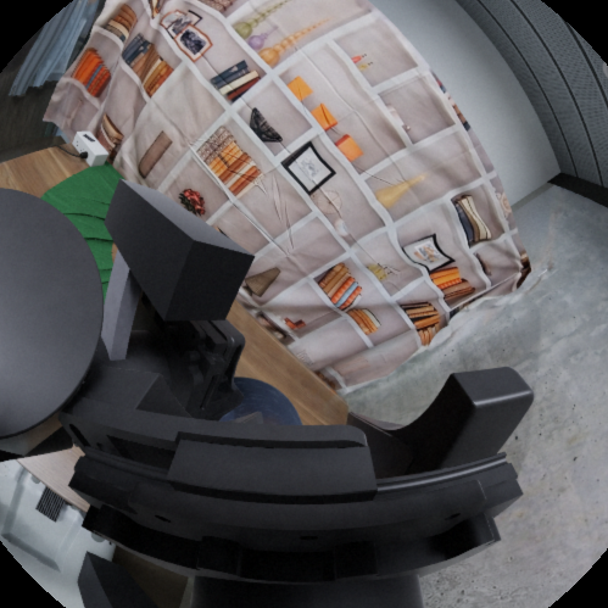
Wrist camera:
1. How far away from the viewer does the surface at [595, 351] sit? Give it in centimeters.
42.0 cm
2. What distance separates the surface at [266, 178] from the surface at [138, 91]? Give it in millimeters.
508 mm
